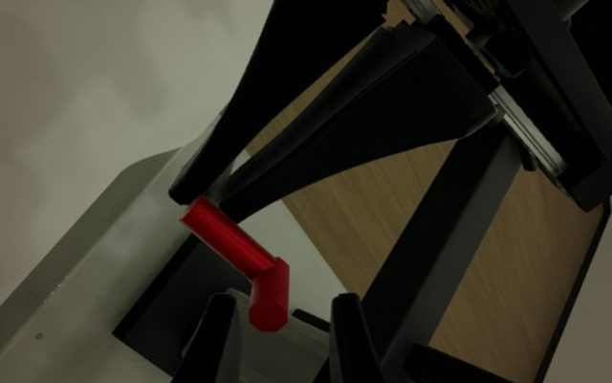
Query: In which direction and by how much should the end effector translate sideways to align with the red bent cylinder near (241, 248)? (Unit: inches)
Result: left 0.4 in
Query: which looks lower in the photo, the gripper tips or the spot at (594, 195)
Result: the gripper tips
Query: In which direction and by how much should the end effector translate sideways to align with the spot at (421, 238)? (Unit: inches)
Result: right 4.2 in
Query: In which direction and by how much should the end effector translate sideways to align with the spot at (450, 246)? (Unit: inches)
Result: right 5.1 in
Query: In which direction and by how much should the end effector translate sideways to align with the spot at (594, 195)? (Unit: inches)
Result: right 3.2 in
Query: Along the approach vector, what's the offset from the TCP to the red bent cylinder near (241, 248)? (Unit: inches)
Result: 0.4 in
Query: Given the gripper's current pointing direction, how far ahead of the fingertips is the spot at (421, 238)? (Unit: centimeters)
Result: 24.0 cm
